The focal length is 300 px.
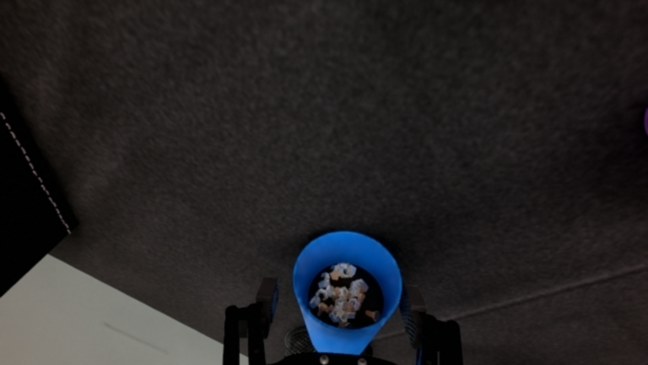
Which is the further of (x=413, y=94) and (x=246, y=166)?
(x=246, y=166)

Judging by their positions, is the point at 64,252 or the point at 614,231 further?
the point at 64,252

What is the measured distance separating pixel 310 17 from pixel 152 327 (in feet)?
1.97

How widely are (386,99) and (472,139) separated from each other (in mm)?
45

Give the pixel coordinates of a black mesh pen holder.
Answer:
(302,330)

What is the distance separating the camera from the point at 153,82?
14.3cm

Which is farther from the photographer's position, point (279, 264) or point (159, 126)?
point (279, 264)

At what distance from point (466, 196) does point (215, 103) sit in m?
0.14

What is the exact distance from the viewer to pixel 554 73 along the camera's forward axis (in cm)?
11.4

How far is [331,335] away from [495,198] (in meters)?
0.11

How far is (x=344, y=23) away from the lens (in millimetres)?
115

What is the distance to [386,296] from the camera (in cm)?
18.3

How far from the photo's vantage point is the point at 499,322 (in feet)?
0.74

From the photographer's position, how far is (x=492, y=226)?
168 mm

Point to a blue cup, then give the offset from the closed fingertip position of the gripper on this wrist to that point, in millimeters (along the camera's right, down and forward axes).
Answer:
(357, 252), offset (13, -16, 22)

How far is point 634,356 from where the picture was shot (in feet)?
0.75

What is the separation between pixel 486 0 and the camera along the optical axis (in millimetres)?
103

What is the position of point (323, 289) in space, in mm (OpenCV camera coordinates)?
(0, 69, 192)

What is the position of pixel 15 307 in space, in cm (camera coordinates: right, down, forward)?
(-43.3, 17.5, 41.6)
